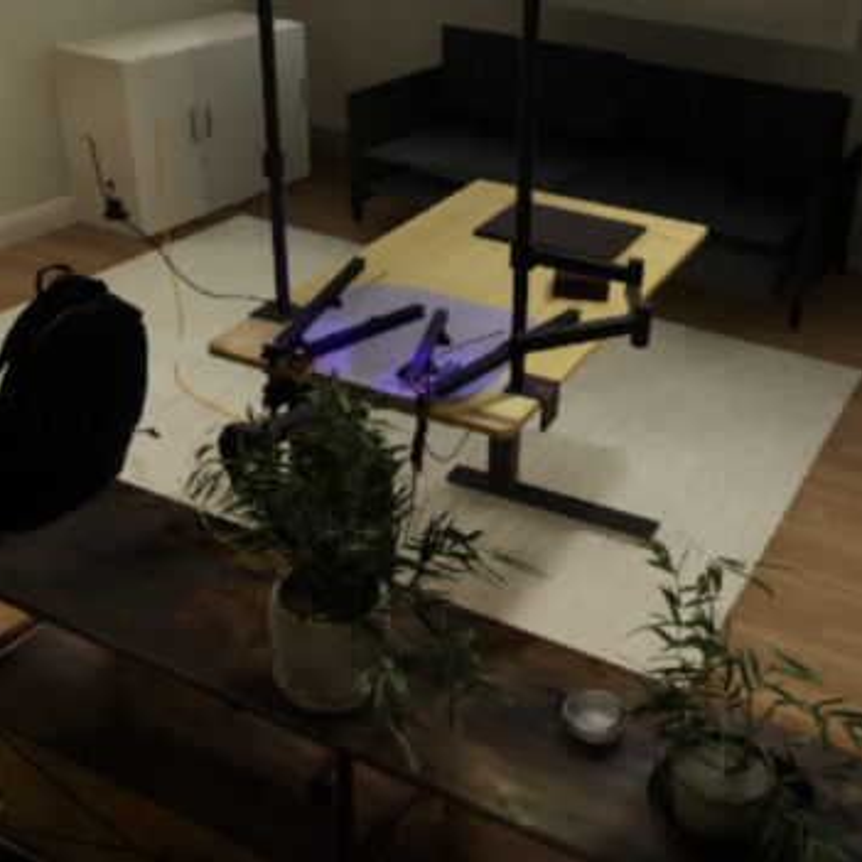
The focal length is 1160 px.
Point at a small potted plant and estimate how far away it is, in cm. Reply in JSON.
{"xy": [703, 769], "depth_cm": 147.0}
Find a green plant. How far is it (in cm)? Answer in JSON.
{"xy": [330, 652], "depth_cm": 156.6}
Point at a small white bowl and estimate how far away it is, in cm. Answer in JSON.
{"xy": [600, 725], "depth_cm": 165.0}
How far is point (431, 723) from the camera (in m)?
1.64
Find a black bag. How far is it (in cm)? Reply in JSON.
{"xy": [6, 475], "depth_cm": 190.1}
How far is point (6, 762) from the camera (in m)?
2.15
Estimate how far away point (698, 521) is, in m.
3.52
